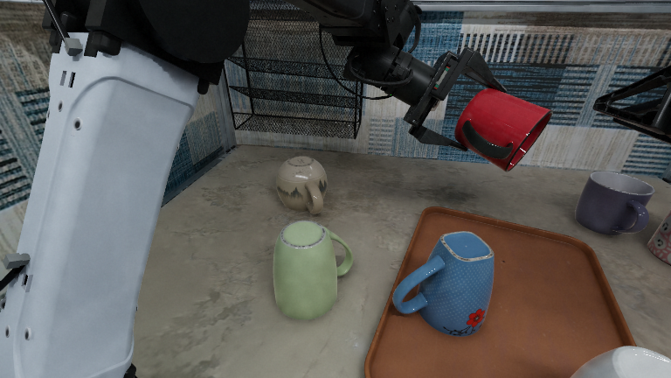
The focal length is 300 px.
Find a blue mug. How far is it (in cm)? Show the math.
Location: (441, 296)
Endpoints: (429, 325), (474, 233)
Span in the image = sqrt((474 - 429)^2 + (325 - 233)^2) = 102 px
Actual span: about 12.3 cm
Distance from the camera = focal length * actual span / span in the image = 300 * 12.3 / 102 = 36.2 cm
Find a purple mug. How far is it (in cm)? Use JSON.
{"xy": [616, 201], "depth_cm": 49.1}
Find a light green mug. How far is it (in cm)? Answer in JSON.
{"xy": [312, 269], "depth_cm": 33.9}
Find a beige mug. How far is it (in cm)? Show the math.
Location: (307, 192)
Endpoints: (297, 210), (305, 155)
Span in the image = sqrt((305 - 297)^2 + (210 - 155)^2) = 56 px
Actual span: about 11.1 cm
Distance from the camera = focal length * actual span / span in the image = 300 * 11.1 / 56 = 59.5 cm
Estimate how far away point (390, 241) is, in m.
0.509
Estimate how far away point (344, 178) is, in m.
0.715
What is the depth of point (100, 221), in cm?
15.5
